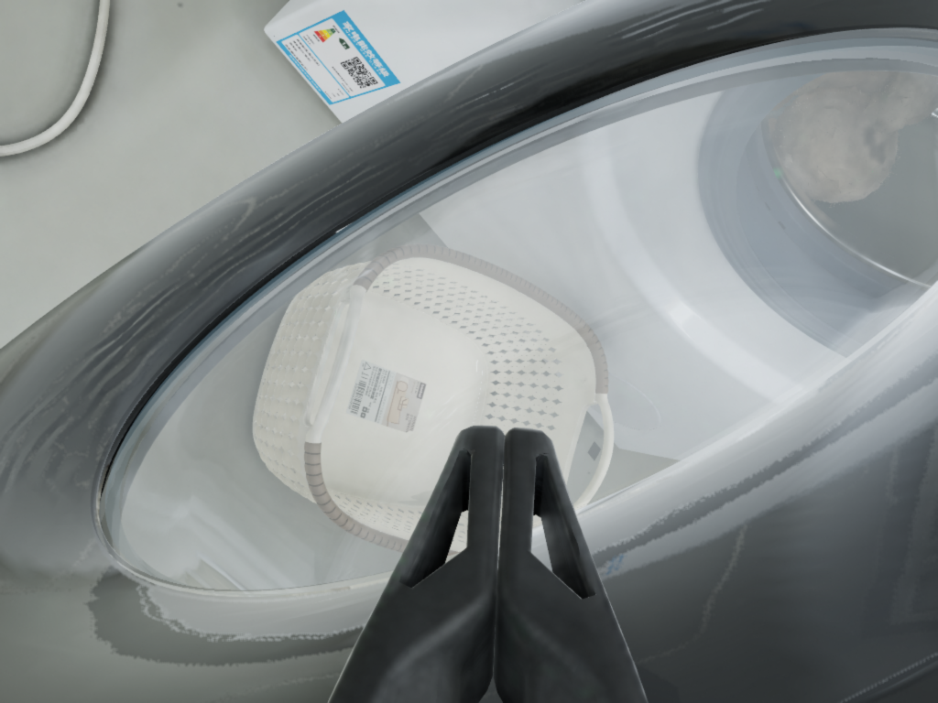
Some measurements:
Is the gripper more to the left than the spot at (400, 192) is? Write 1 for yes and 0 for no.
0

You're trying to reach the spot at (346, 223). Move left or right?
left

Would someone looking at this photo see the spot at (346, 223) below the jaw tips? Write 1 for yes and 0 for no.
0

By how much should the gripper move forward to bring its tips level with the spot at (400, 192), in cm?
31.2cm

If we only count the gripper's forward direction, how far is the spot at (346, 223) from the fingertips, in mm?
295mm

